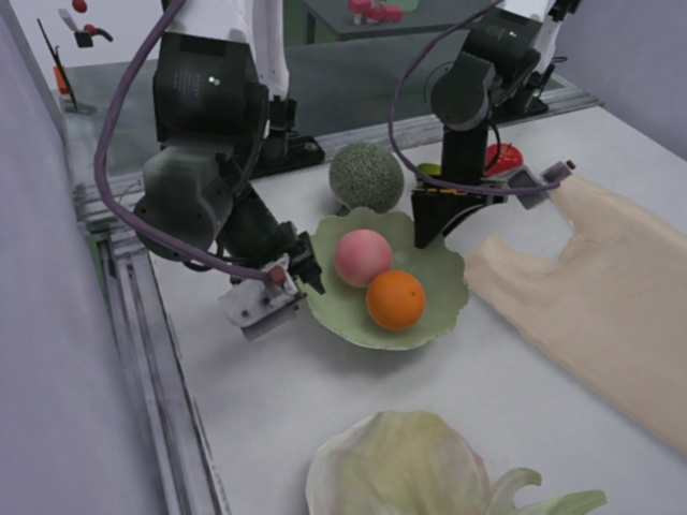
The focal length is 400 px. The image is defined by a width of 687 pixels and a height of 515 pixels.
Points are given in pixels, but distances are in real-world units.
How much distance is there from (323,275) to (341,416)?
18.9 centimetres

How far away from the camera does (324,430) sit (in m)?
0.442

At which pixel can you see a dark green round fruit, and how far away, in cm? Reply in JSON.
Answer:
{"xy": [361, 178], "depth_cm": 58.0}

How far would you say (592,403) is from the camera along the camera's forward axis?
498 millimetres

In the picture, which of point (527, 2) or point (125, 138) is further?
point (125, 138)

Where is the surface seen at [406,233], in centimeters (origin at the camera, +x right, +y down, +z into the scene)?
(9.3, -3.6, 59.2)

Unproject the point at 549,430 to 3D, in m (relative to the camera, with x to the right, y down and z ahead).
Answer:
(0.241, 0.203, 0.470)

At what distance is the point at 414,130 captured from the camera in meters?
0.866

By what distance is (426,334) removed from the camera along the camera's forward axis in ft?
1.627

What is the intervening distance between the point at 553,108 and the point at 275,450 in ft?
3.318

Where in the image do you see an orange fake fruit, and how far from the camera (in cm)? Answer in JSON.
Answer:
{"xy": [391, 294], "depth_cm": 48.2}

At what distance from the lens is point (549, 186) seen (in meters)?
0.450

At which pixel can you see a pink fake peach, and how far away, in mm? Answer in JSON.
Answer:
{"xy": [354, 265], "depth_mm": 515}

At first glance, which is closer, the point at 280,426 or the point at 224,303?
the point at 224,303

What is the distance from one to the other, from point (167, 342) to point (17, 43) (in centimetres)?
54.1

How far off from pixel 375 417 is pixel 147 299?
34.2 centimetres

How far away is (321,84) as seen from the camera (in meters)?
0.945

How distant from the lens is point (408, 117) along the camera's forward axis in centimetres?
89.2

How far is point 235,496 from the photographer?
39.3cm

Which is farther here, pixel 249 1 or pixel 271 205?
pixel 271 205
